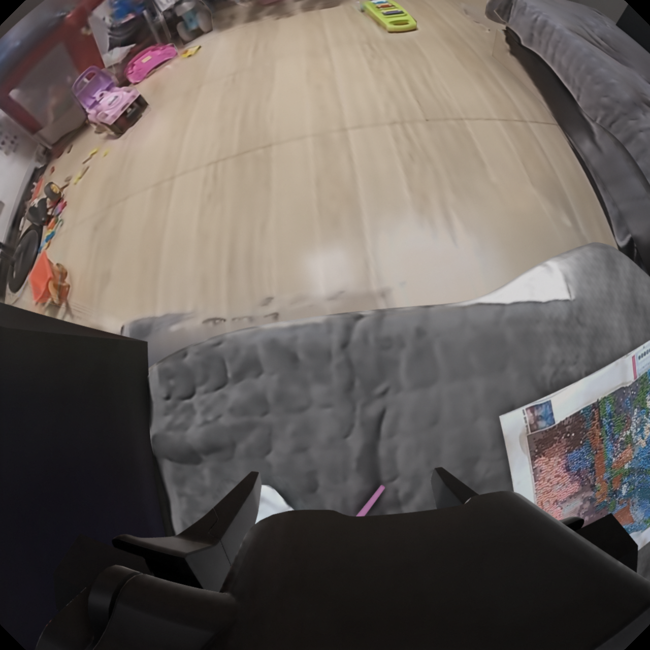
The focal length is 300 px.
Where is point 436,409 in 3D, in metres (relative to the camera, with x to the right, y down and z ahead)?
(0.116, 0.087, 0.294)

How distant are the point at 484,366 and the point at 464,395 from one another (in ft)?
0.13

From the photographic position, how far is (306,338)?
336 mm

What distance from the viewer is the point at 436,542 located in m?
0.03

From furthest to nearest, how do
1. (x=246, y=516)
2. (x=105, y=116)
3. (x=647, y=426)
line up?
(x=105, y=116), (x=647, y=426), (x=246, y=516)

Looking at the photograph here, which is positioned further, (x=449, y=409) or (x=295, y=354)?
(x=295, y=354)

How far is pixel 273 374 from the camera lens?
332 mm

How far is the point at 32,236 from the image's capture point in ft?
3.41

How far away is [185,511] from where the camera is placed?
1.016 ft

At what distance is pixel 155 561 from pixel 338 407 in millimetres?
259

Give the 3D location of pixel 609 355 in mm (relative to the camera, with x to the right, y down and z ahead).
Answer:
(350, 38, 258)

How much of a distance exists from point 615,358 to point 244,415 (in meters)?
0.46

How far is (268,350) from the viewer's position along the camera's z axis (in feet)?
1.11

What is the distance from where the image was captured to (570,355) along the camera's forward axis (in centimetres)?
27.4

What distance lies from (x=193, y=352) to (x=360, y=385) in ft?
0.68

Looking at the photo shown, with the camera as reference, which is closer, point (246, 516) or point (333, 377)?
point (246, 516)

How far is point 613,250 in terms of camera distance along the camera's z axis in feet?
0.91
